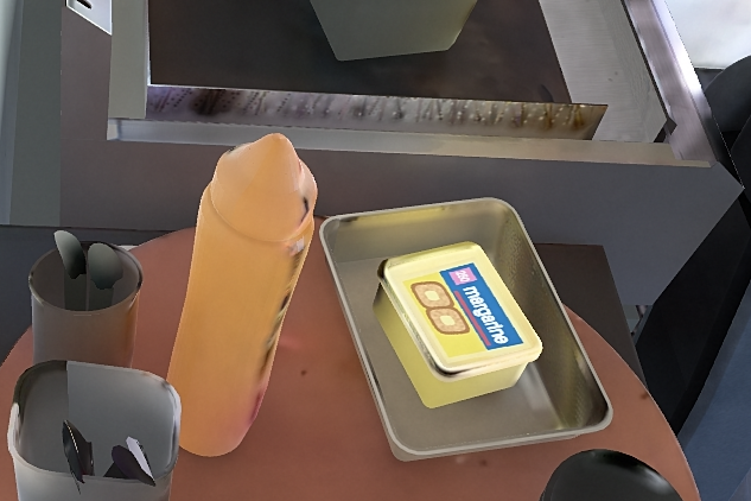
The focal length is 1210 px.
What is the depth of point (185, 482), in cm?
95.3
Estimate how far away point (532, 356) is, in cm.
100.1
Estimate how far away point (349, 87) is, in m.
1.157
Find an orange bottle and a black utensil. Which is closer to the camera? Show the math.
Orange bottle: pixel (237, 285), depth ≈ 80.9 cm
Black utensil: pixel (77, 457), depth ≈ 72.9 cm
Comparison: 72.9 < 80.9
Closer: black utensil
